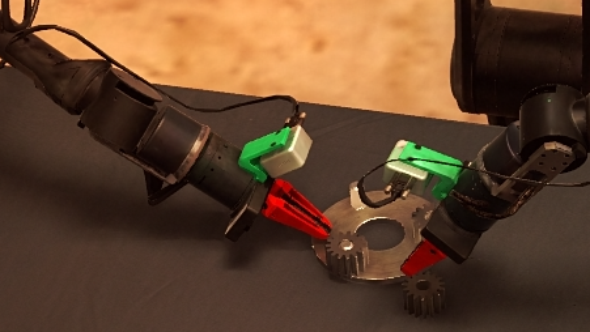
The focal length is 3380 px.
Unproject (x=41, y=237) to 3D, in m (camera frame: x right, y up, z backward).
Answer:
(-0.258, -0.072, -3.434)

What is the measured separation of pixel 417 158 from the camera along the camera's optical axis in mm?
3119

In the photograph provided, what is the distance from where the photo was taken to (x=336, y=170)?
3478 mm

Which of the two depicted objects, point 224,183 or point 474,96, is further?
point 474,96

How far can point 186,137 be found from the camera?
3324 mm

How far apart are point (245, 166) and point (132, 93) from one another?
132 mm

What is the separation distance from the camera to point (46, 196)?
3.48 metres

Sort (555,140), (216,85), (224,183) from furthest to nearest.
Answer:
(216,85) > (224,183) > (555,140)

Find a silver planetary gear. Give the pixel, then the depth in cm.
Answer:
[359,259], 333.0 cm

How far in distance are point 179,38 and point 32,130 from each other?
1619 millimetres

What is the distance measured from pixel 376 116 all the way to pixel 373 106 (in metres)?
1.47

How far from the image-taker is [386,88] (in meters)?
5.04

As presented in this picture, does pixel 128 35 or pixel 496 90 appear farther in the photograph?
pixel 128 35

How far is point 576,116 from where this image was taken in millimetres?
3092

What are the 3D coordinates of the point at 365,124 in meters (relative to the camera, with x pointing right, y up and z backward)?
(0.074, 0.043, -3.533)

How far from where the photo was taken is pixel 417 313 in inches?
129.48

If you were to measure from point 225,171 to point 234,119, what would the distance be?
235 millimetres

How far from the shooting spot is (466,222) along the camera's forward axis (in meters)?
3.20
